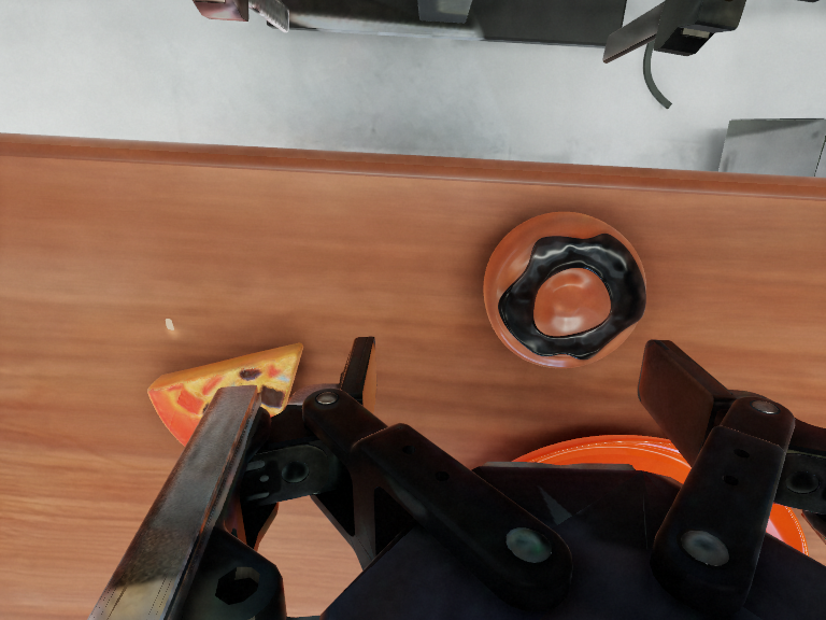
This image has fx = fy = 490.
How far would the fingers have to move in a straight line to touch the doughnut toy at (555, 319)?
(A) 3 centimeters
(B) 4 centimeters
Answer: A
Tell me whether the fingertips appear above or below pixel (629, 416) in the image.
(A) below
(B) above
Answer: B
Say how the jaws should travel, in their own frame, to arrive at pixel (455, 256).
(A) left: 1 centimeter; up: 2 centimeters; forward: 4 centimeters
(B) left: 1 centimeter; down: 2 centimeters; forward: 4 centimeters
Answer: A
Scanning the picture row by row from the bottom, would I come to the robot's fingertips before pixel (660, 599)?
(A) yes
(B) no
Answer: B
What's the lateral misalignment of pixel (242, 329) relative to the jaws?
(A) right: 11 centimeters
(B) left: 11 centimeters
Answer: B
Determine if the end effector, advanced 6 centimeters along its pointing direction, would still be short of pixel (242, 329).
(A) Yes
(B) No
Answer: B
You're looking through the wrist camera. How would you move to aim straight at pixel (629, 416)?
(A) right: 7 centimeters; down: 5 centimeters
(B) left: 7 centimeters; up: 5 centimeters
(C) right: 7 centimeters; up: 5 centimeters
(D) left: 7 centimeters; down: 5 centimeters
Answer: A
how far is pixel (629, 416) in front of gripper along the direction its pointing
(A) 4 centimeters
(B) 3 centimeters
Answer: A
